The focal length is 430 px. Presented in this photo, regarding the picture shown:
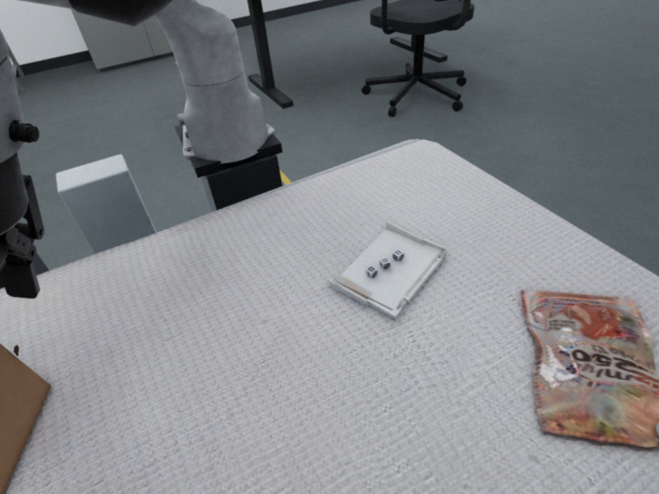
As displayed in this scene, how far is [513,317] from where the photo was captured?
507 mm

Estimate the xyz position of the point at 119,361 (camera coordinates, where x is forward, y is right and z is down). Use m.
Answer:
(0.501, -0.245, 0.134)

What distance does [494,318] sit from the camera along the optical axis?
50.8 centimetres

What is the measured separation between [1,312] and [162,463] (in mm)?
347

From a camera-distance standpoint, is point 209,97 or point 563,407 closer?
point 563,407

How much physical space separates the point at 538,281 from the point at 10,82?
1.807 ft

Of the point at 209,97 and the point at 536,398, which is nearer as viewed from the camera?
the point at 536,398

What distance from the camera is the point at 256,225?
67.7 cm

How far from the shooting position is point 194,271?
1.991 ft

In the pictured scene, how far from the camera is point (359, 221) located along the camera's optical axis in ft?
2.177

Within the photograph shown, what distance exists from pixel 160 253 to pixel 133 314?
0.383 feet

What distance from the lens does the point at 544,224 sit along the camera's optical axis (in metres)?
0.626

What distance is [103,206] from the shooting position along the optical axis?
31.27 inches

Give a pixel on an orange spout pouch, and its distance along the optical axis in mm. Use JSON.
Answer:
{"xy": [597, 375], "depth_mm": 427}

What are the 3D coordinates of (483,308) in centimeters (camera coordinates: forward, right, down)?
(51.9, 18.5, 7.4)

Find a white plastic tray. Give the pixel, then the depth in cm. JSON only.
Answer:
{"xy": [403, 287], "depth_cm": 54.6}

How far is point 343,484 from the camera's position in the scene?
1.261ft

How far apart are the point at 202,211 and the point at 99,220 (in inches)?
43.33

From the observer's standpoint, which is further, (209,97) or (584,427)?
(209,97)
